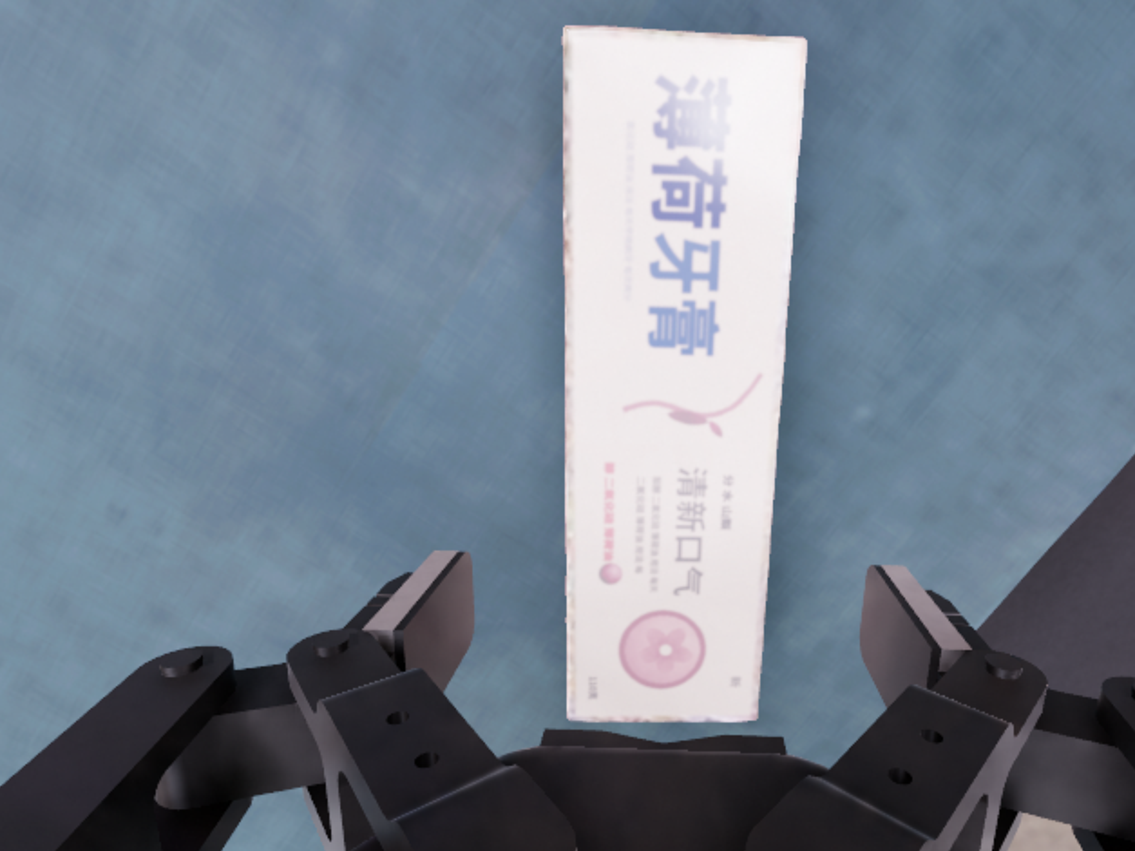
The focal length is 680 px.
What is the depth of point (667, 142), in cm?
17.0
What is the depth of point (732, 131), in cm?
17.0
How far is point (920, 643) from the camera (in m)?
0.113
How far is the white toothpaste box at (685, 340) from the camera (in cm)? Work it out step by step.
Physical span: about 19.2 cm
Edge pixels: (685, 33), (685, 722)
Apparent span = 722 - 33 = 689 px
Distance = focal length * physical span / apparent span = 680 * 19.2 / 689 = 18.9 cm
